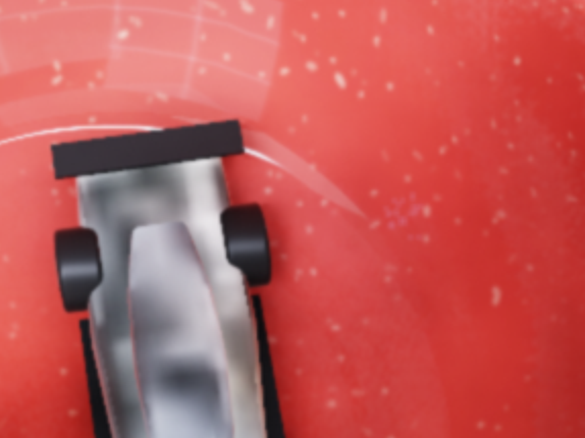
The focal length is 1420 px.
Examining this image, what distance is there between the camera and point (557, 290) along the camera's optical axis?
0.197 metres

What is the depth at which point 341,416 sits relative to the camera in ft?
0.684

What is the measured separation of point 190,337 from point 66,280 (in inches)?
0.82

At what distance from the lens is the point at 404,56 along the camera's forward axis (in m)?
0.205

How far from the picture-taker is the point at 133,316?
198mm

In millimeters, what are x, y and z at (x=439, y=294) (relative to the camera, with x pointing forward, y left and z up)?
(211, -21, -11)

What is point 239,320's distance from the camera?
203 mm

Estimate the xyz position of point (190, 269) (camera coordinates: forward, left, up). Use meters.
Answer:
(0.202, 0.014, -0.007)

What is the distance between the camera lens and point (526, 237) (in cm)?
20.1

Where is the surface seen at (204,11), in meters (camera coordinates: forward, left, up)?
(0.213, 0.013, 0.031)

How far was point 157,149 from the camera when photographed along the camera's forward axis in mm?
208

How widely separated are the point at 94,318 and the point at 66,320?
12mm

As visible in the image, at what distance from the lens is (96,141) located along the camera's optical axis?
20.8cm

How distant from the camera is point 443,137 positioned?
0.680 feet
